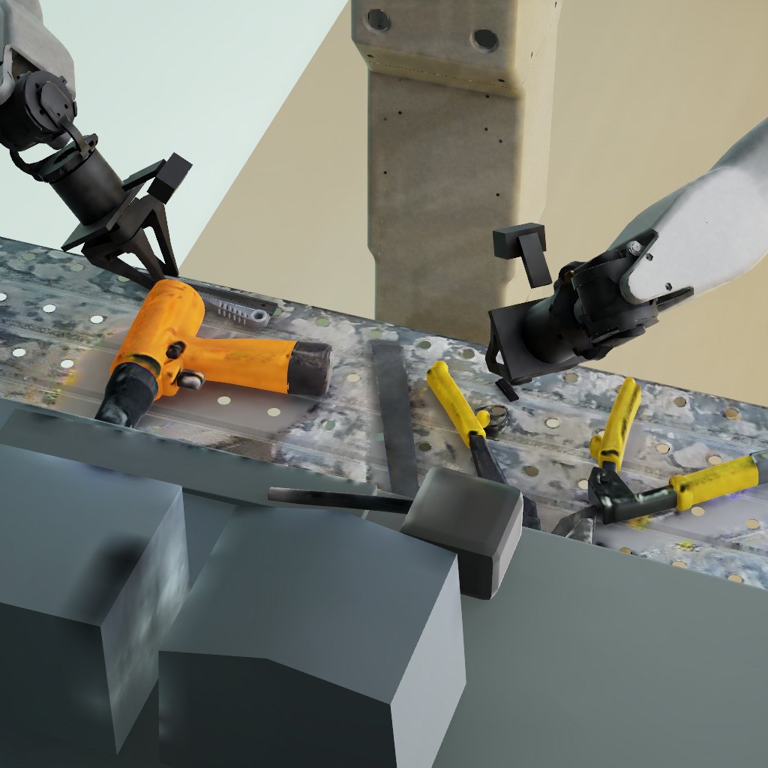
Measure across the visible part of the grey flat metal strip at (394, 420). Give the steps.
True size ≈ 2.9 cm
Endpoints: (381, 422), (411, 418)
Apparent size = √((411 − 381)² + (422 − 418)²) = 30 px
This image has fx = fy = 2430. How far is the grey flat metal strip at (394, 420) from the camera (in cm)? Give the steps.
Distance from the camera = focal length × true size ÷ apparent size = 2430 × 2.9 ÷ 30 = 234.9 cm
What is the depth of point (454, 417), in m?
2.254
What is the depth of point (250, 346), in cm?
228.2
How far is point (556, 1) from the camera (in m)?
2.756
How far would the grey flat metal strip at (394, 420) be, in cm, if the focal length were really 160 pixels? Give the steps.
Distance from the camera = focal length × true size ÷ apparent size = 160 × 2.9 ÷ 30 = 15.5 cm
